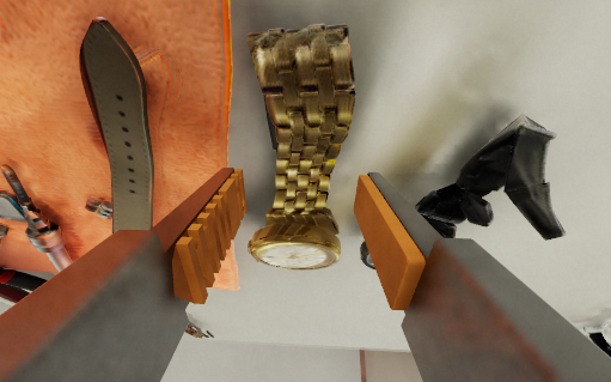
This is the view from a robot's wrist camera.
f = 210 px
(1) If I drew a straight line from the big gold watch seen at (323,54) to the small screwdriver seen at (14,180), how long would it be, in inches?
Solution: ~6 inches
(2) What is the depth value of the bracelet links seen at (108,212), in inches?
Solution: ~4 inches
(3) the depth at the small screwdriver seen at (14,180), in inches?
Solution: ~4 inches
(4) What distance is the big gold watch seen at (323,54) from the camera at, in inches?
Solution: ~2 inches
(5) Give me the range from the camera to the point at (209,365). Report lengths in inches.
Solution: ~58 inches
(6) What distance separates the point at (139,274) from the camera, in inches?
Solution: ~1 inch
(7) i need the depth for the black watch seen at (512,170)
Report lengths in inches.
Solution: ~3 inches
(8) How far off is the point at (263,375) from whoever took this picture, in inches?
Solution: ~60 inches
